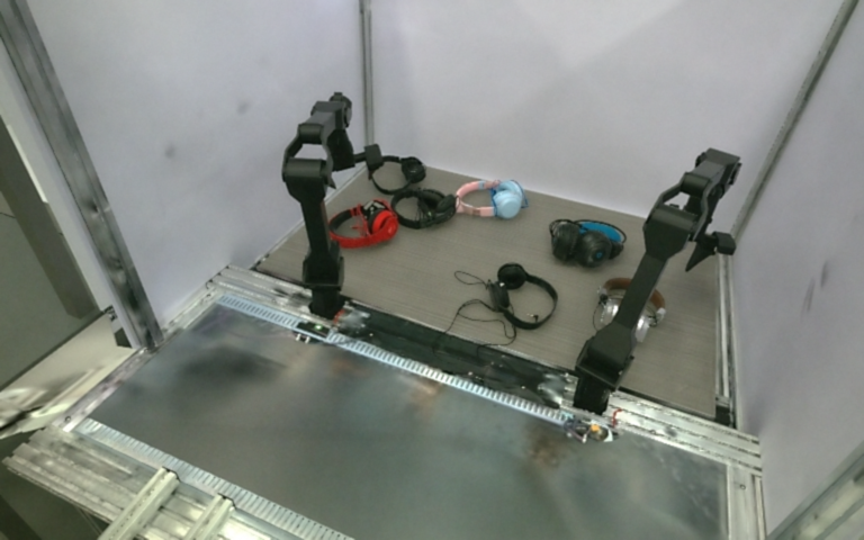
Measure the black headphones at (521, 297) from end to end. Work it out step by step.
Physical size ≈ 14.9 cm
Edges: (497, 281), (551, 317)
Size in the image = √((551 − 497)² + (317 − 281)²) = 65 px
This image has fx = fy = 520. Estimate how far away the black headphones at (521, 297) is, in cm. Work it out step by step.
Distance = focal length × physical size ÷ size in the image = 520 × 14.9 ÷ 65 = 119.2 cm
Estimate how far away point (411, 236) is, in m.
1.469
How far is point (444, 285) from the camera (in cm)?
131.1
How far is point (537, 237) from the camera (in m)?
1.493
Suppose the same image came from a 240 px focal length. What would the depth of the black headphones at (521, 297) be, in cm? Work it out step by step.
Distance = focal length × physical size ÷ size in the image = 240 × 14.9 ÷ 65 = 55.0 cm
